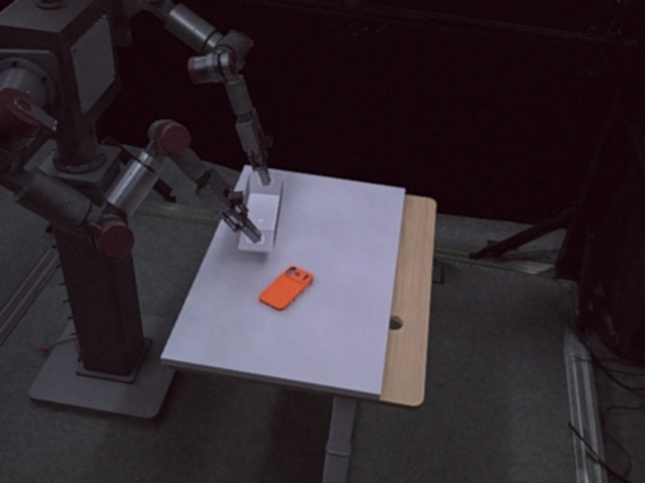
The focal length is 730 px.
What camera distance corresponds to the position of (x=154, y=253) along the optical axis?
289.7 cm

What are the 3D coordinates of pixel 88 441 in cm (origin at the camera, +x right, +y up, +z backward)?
(-71.3, -60.9, -221.3)

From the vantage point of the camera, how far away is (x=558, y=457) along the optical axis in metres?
2.280

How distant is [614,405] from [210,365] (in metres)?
1.514

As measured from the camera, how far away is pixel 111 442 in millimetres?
2215

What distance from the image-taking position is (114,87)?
1871 mm

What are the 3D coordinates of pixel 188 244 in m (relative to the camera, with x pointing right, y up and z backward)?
(-0.543, -0.010, -2.954)

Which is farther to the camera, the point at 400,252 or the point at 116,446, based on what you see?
the point at 116,446

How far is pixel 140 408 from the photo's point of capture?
2.265 m

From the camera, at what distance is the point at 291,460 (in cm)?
220.8

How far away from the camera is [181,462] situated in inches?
85.75

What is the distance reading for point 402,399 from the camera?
1.618m

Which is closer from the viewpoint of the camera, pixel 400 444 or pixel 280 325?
pixel 280 325

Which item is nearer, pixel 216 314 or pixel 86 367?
pixel 216 314

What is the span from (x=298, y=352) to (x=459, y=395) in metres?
0.958

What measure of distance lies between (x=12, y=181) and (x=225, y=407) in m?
1.182

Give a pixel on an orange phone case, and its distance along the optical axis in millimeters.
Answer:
(284, 285), 1831 millimeters

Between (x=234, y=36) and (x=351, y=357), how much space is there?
2.989 feet
